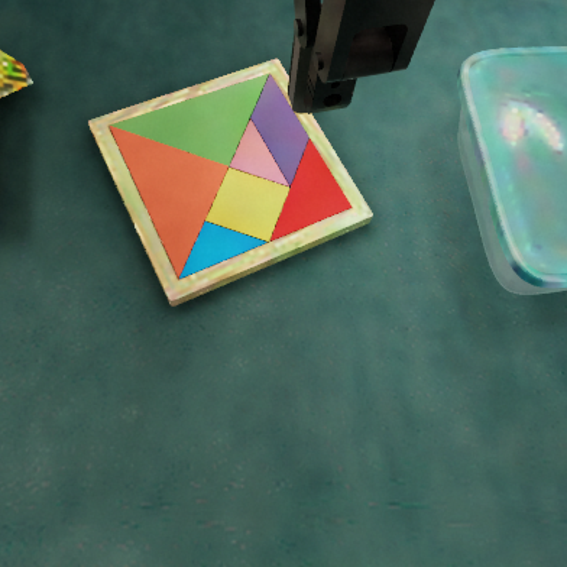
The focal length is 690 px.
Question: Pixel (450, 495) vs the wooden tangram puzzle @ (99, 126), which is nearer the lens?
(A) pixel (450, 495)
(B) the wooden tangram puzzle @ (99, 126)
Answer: (A)

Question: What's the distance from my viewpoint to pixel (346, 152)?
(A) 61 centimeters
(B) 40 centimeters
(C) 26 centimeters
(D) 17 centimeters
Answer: (B)

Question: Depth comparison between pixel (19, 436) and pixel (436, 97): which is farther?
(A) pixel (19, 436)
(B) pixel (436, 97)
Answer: (B)

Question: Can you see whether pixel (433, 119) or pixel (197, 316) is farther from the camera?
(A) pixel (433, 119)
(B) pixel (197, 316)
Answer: (A)

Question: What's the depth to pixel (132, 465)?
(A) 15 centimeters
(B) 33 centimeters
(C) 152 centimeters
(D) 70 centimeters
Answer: (B)

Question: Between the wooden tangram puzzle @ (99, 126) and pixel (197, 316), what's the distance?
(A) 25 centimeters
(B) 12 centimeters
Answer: (B)

